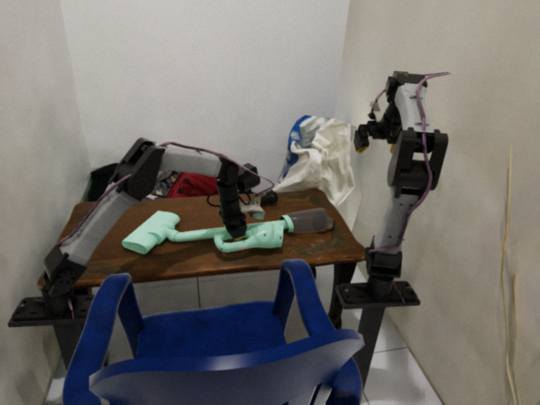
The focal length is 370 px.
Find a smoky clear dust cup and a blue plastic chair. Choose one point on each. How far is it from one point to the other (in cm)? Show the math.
Smoky clear dust cup: pixel (314, 223), depth ≈ 125.6 cm
Blue plastic chair: pixel (230, 338), depth ≈ 88.9 cm
Gap in the image plane ≈ 35.3 cm
Depth gap = 125.6 - 88.9 = 36.7 cm
Straight-line distance = √(gap in the image plane² + depth gap²) = √(35.3² + 36.7²) = 50.9 cm
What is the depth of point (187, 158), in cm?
92.8
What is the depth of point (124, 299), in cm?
80.8
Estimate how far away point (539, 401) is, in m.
0.860
